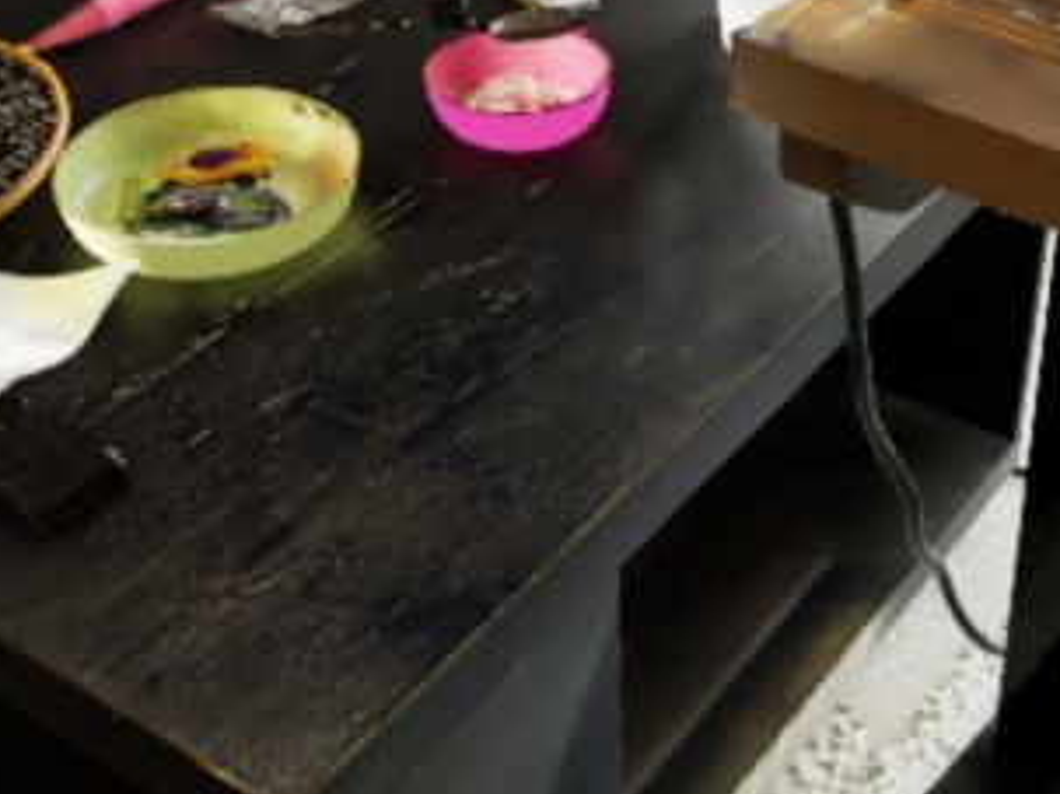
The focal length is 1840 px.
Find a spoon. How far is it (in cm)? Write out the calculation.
Location: (512, 29)
Endpoints: (473, 24), (593, 24)
Apparent size = 593 - 473 = 120 px
Physical size ≈ 7.4 cm
Distance from the camera = focal length × physical size / apparent size = 1840 × 7.4 / 120 = 113.5 cm
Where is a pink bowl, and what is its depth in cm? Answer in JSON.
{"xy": [467, 61], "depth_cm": 124.5}
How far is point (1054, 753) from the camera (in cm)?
109.1
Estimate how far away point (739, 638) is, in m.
1.304
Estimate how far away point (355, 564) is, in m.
0.874
